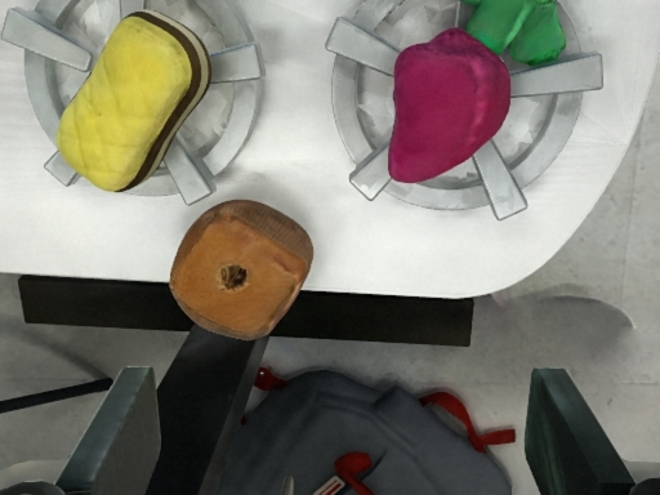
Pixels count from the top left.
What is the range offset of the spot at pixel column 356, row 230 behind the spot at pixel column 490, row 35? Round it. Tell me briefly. The gap is 8 cm.
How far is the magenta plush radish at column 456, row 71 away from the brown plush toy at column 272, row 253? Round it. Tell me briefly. It comes to 13 cm.
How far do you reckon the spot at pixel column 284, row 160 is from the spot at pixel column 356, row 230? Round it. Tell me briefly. Best guess: 6 cm.
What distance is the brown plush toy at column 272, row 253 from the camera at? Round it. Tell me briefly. Roughly 35 cm.
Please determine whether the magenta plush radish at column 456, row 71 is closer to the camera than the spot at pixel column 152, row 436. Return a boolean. false
